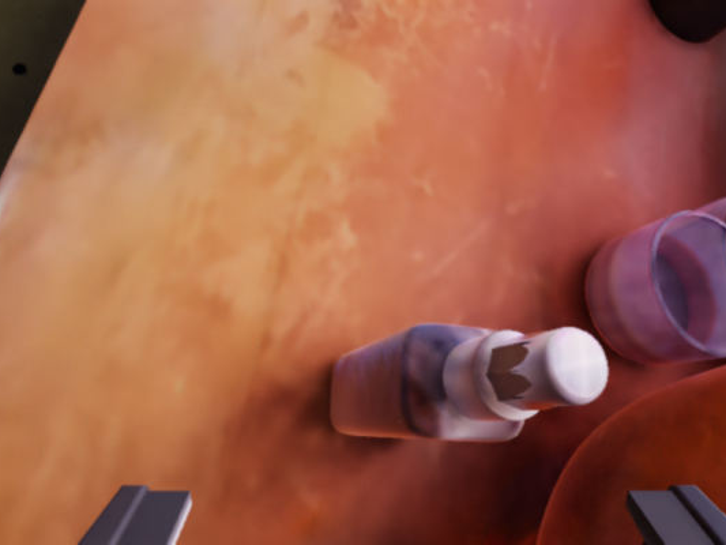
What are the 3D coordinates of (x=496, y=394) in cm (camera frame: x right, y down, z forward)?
(3.5, 3.2, 14.2)

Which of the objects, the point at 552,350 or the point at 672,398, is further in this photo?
the point at 672,398

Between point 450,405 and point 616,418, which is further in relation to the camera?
point 616,418

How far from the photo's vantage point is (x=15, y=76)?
20.98 inches

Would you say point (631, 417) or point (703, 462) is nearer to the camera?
point (703, 462)

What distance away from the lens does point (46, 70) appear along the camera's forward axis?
1.785 feet

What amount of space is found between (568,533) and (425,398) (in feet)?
0.238

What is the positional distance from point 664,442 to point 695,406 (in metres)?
0.015

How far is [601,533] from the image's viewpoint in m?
0.168

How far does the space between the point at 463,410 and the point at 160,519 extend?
0.301 feet

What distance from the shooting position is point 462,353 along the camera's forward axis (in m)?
0.155

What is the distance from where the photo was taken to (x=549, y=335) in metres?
0.126

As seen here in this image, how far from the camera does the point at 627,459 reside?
174mm

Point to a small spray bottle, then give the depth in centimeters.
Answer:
[363,378], 20.1 centimeters

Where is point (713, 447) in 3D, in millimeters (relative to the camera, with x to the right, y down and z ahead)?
(97, 48, 152)

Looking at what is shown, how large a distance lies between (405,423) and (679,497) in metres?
0.081

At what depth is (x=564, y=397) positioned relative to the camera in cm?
12.2

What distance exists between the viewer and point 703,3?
35.6cm
